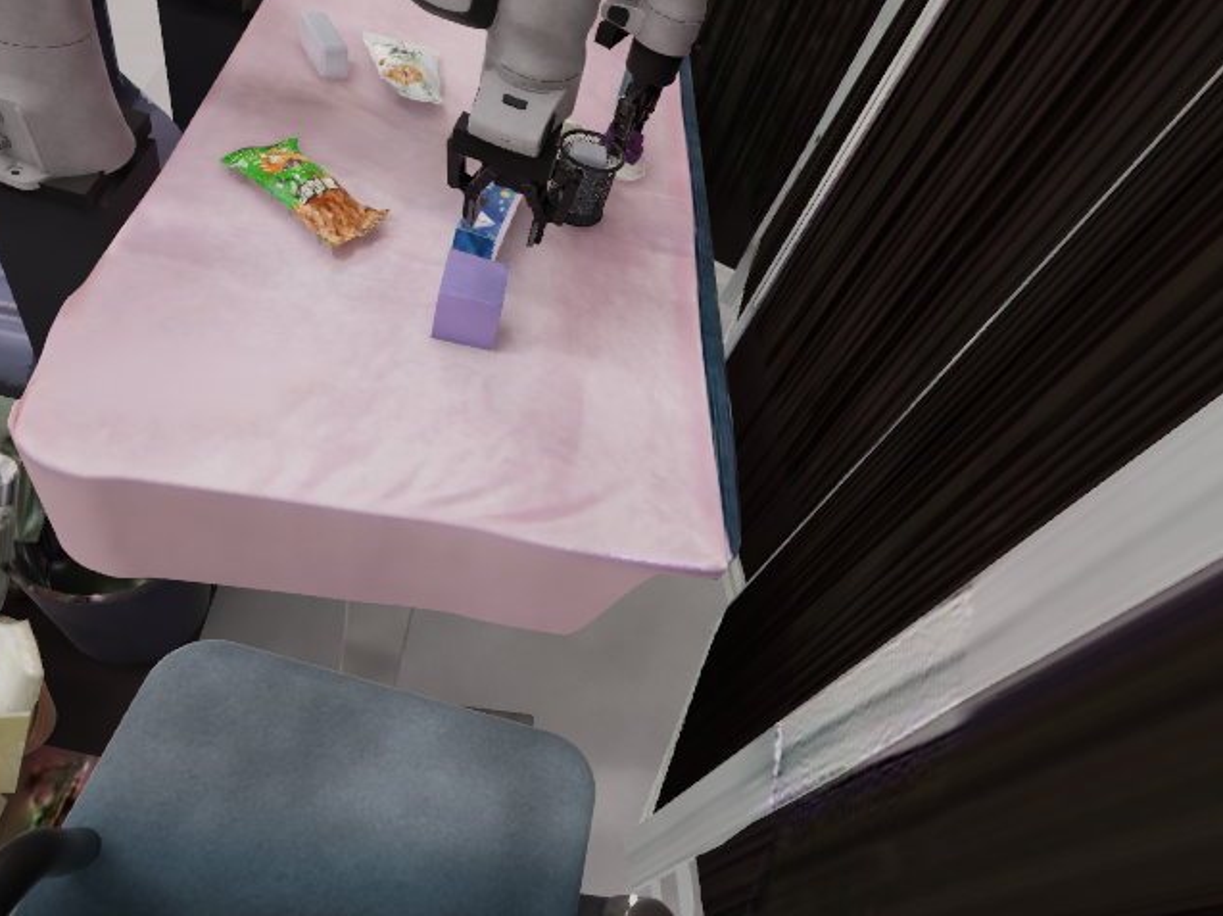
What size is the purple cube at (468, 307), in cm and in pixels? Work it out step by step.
Physical span ≈ 9.8 cm
Edge pixels: (460, 343), (480, 257)
Span in pixels = √((480 − 460)² + (343 − 257)²) = 88 px
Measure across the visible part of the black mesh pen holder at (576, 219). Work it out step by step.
Physical span ≈ 12.5 cm
Edge pixels: (591, 131), (591, 226)
Span in pixels = 226 − 131 = 95 px
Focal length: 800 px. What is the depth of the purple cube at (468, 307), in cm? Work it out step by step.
Distance = focal length × physical span ÷ span in pixels = 800 × 9.8 ÷ 88 = 89.1 cm
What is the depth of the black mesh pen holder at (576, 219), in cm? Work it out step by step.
Distance = focal length × physical span ÷ span in pixels = 800 × 12.5 ÷ 95 = 105.3 cm
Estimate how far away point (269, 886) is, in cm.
79.8
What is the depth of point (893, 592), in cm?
80.8
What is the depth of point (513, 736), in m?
0.948
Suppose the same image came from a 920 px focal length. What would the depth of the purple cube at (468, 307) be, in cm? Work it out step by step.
Distance = focal length × physical span ÷ span in pixels = 920 × 9.8 ÷ 88 = 102.5 cm
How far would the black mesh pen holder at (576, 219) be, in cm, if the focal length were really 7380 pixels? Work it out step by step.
Distance = focal length × physical span ÷ span in pixels = 7380 × 12.5 ÷ 95 = 971.1 cm
